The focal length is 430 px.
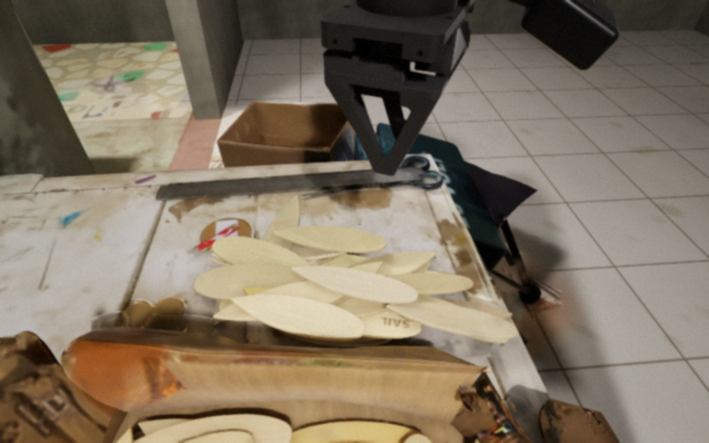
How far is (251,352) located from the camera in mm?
225

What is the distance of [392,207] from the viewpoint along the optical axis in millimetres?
498

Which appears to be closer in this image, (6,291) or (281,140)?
(6,291)

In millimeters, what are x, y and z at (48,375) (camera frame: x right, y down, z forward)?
(-161, 81, 227)

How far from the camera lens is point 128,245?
17.49 inches

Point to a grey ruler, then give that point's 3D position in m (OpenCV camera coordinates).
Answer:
[168, 189], at (-0.222, -0.038, 0.515)

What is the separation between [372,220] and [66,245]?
1.048 ft

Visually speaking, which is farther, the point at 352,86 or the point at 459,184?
the point at 459,184

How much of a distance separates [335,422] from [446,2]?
0.270 m

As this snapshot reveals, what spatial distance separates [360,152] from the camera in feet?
3.362

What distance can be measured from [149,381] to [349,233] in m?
0.220

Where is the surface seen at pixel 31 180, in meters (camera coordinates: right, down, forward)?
(-0.397, -0.051, 0.531)

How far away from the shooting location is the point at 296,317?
331 millimetres

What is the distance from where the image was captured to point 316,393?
0.866 feet

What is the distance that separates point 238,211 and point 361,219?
139mm

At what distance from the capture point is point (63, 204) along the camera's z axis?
1.625ft

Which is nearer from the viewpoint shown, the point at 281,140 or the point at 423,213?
the point at 423,213

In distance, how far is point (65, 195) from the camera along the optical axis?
509mm
